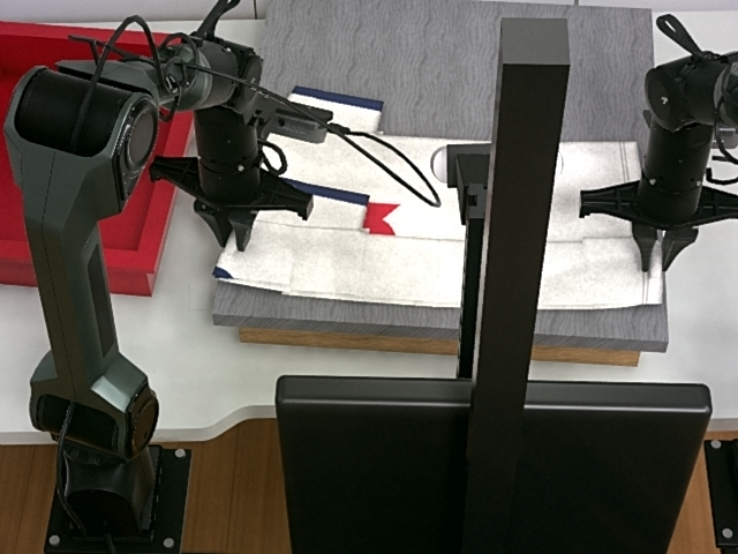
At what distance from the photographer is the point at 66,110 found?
1.06 meters

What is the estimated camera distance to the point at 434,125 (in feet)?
5.34

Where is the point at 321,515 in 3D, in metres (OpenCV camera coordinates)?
(-0.034, 0.170, 1.056)

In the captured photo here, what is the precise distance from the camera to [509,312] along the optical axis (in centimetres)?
80.6

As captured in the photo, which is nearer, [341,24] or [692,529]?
[341,24]

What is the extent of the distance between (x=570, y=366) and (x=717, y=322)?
0.17 metres

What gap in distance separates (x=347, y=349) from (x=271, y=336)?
0.08m

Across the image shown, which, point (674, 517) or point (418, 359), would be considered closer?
point (674, 517)

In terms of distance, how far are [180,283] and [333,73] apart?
0.988 feet

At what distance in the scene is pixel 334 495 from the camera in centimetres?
103.3

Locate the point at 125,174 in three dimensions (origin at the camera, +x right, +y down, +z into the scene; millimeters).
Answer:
(-177, -74, 1072)

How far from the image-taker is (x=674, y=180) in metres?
1.35

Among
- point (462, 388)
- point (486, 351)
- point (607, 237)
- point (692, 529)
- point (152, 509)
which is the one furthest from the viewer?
point (692, 529)

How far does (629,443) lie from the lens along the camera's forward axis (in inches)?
38.04

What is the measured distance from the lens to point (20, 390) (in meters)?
1.51

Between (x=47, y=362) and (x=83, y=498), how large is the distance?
12.9 cm

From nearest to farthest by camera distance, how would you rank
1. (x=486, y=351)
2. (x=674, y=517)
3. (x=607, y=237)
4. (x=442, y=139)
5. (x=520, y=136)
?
(x=520, y=136)
(x=486, y=351)
(x=674, y=517)
(x=607, y=237)
(x=442, y=139)

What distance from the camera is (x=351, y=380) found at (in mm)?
952

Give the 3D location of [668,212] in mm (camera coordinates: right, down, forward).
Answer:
(279, -60, 1378)

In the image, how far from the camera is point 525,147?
2.300ft

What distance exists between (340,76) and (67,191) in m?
0.66

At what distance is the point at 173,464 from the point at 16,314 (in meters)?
0.30

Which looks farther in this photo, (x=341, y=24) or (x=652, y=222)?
(x=341, y=24)
